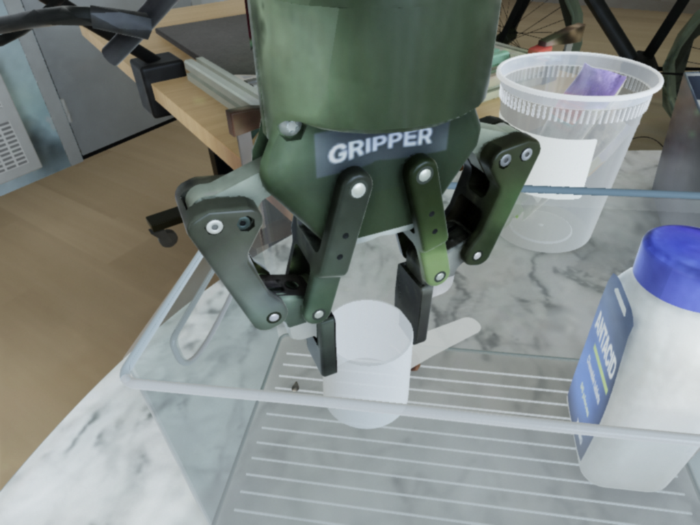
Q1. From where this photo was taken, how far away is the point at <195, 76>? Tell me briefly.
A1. 88.0 centimeters.

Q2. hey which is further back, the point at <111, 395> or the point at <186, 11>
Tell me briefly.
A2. Farther: the point at <186, 11>

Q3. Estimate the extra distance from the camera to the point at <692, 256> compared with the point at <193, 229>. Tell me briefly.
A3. The point at <692, 256> sits 3.4 centimeters further back.

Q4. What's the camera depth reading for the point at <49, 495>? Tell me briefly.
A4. About 26.9 centimeters.

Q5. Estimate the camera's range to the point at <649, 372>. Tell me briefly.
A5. Roughly 19.9 centimeters.

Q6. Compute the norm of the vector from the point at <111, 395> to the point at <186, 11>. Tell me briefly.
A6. Just about 137.4 centimeters.

